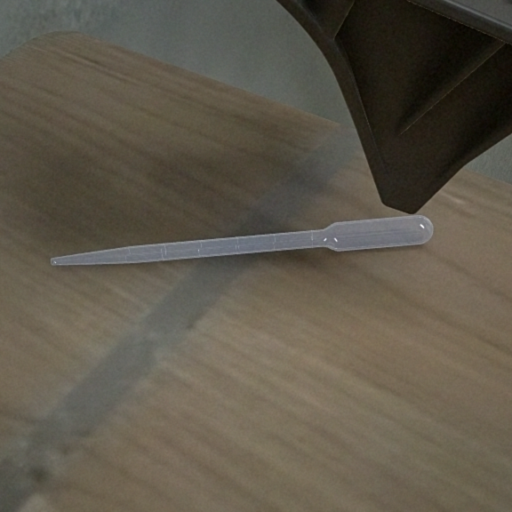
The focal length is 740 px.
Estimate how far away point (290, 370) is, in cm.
26.0
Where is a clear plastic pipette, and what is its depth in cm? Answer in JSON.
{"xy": [413, 230], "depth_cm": 28.4}
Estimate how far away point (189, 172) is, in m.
0.342
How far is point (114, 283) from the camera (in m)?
0.300
